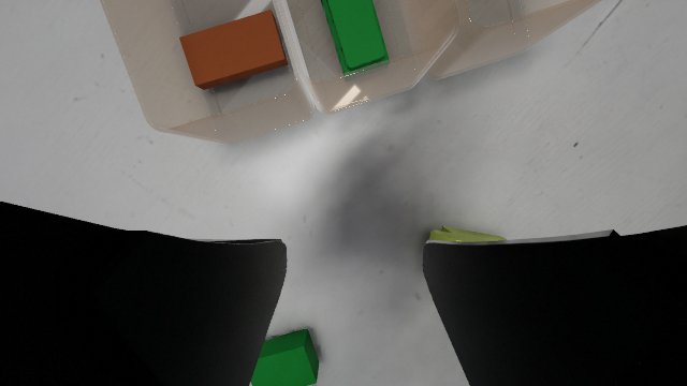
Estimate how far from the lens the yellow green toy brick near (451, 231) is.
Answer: 0.170 meters
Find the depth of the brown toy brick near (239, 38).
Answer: 0.152 meters
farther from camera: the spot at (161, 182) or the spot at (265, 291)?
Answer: The spot at (161, 182)
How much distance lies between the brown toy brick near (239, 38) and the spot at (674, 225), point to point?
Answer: 0.356 meters
